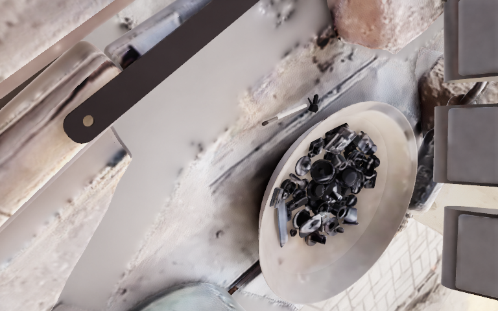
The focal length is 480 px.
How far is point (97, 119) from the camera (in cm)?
19.6
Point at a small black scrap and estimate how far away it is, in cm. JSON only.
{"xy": [365, 170], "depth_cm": 47.7}
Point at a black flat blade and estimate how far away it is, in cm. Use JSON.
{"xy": [228, 12], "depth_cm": 22.2}
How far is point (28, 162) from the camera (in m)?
0.19
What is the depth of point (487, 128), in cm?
16.2
